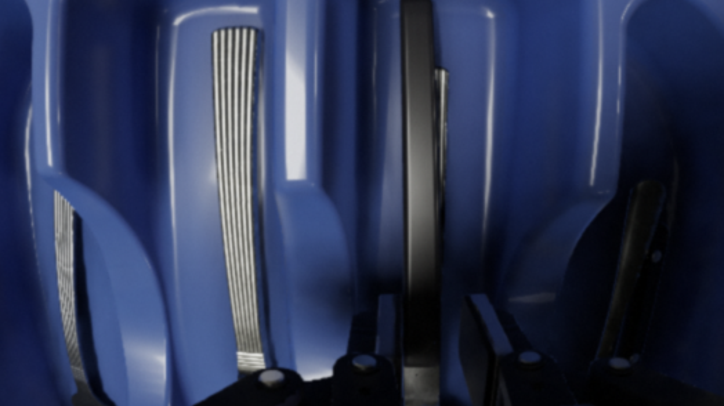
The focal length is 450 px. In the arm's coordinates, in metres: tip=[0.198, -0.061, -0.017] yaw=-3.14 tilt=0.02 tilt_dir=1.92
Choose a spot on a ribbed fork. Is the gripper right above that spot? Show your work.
Ribbed fork: pixel (86, 399)
Spot straight below the gripper: (428, 315)
Gap right in the picture ≈ -0.142 m
Gap up in the picture ≈ -0.057 m
Picture right, in the arm's axes = (cos(yaw), sin(yaw)) = (cos(-3.14), sin(-3.14)) = (-1.000, -0.002)
Picture up, in the arm's axes = (-sin(yaw), cos(yaw)) = (0.002, -1.000)
Move = gap right × picture right + gap up × picture up = -0.142 × (-1.000, -0.002) + (-0.057) × (0.002, -1.000) = (0.142, 0.057) m
Target = tip + move = (0.198, -0.061) + (0.142, 0.057) = (0.340, -0.004) m
Distance to move = √(0.142² + 0.057²) = 0.153 m
Lined up (within 0.02 m)? 0.153 ≥ 0.02, so no
